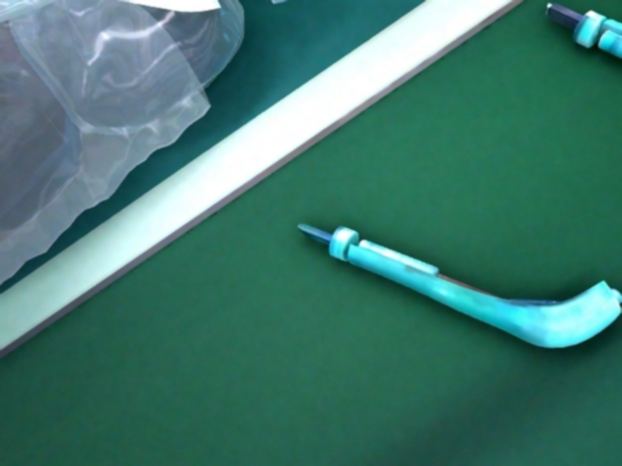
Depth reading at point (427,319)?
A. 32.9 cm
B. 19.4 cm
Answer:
A
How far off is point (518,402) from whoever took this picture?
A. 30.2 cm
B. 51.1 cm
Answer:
A
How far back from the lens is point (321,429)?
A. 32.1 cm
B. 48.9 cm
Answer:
A
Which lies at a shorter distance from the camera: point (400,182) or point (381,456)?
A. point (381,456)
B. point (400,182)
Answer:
A
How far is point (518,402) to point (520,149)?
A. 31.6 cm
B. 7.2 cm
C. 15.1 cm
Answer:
C
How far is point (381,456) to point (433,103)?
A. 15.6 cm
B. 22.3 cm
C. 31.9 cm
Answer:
B
